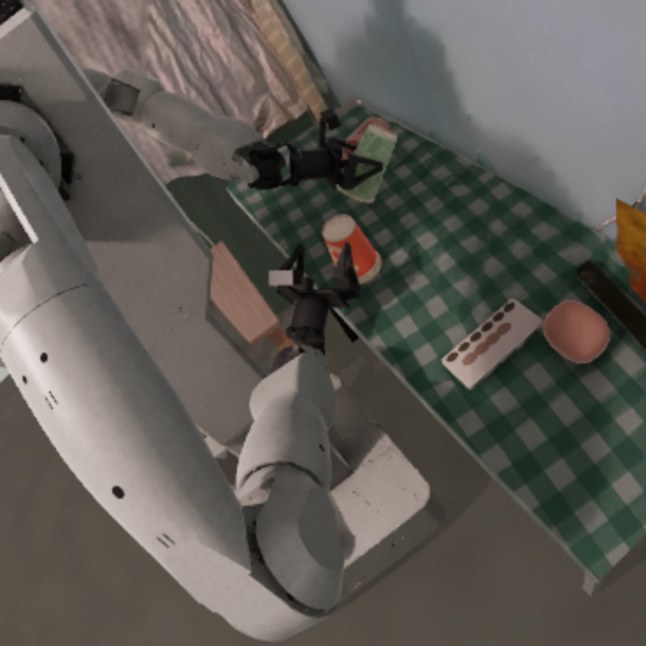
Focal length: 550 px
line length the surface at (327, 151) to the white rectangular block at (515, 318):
0.463 m
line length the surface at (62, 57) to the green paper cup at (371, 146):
0.619 m
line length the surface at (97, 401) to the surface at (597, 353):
0.644 m
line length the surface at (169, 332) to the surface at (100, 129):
0.323 m
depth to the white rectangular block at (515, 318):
0.826 m
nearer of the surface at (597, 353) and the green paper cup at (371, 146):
the surface at (597, 353)
